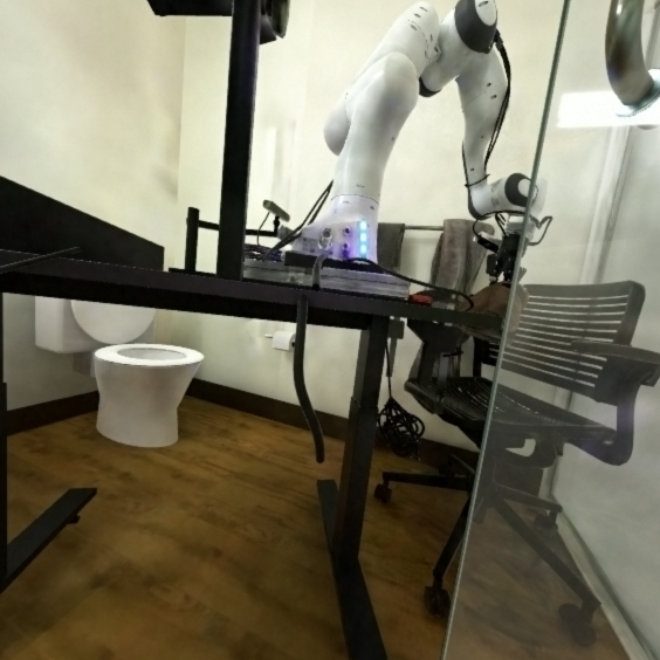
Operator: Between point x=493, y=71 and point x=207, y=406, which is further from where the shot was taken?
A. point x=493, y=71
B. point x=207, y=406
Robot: B
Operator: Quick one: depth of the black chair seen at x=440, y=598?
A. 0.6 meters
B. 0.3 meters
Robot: A
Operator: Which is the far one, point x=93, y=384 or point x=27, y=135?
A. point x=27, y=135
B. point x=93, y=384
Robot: B
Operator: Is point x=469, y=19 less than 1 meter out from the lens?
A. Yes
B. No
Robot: A
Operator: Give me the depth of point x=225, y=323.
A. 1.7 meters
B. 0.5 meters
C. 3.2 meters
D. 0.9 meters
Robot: A
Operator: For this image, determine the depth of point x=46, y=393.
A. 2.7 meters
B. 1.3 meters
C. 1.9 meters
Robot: B
